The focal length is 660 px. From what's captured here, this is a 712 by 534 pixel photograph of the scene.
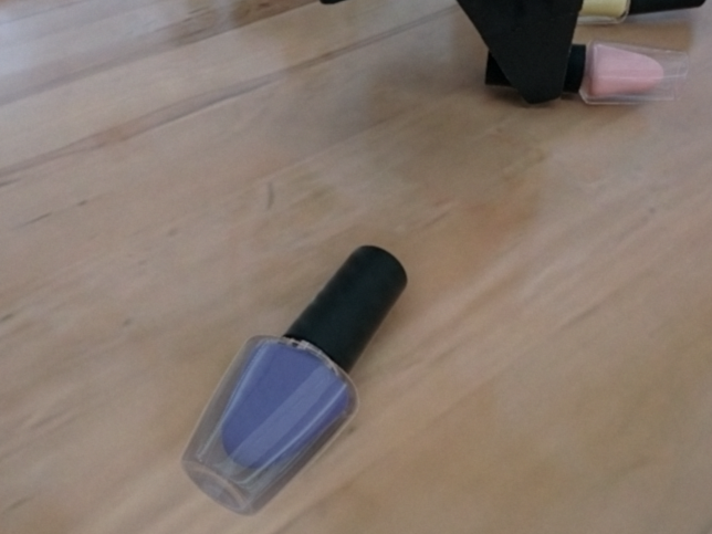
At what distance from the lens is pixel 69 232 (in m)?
0.181

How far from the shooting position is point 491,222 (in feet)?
0.588

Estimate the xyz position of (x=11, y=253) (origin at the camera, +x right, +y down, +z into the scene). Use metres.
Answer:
(-0.092, -0.004, 0.176)

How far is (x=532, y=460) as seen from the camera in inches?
5.10

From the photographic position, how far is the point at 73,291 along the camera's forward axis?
16.5 cm

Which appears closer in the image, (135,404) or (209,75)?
(135,404)

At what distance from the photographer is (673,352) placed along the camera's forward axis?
14.7cm

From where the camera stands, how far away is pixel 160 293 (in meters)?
0.164

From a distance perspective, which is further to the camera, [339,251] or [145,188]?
[145,188]

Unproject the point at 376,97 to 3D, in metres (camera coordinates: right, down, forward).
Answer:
(0.007, -0.058, 0.227)

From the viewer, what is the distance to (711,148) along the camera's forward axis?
0.200 m

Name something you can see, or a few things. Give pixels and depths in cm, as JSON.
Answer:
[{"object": "purple-blue nail polish", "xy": [280, 409], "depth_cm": 11.9}, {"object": "pale pink nail polish", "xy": [636, 67], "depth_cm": 20.5}]

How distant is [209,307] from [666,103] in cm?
16.3

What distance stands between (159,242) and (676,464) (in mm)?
132

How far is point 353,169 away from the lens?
19.8 centimetres

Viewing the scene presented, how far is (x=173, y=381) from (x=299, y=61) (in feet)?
0.481

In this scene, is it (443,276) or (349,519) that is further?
(443,276)
